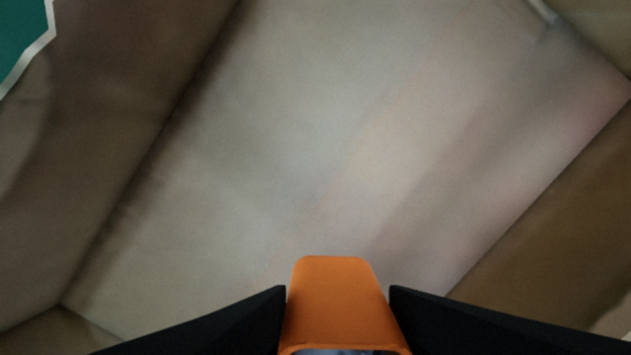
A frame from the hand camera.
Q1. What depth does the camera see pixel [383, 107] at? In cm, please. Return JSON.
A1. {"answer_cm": 12.7}

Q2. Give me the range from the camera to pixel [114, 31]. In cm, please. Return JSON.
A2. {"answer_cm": 7.8}

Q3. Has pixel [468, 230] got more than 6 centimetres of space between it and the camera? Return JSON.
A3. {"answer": true}

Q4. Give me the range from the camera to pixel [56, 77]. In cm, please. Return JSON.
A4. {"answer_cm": 7.2}

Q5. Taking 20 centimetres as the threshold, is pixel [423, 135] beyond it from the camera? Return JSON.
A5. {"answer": false}

